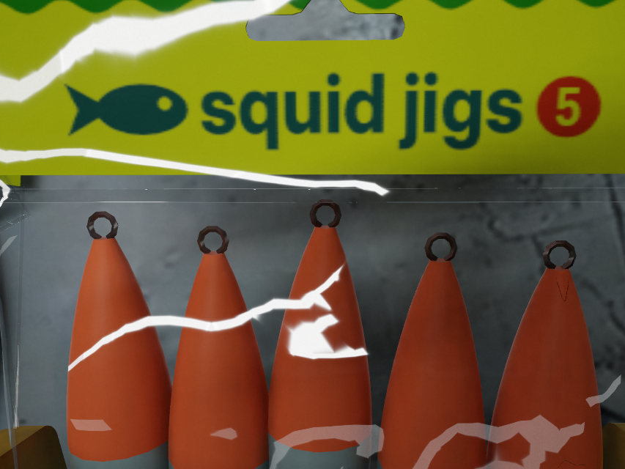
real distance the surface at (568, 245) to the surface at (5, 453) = 85 millimetres
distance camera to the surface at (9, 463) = 81 millimetres
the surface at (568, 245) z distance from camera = 78 millimetres
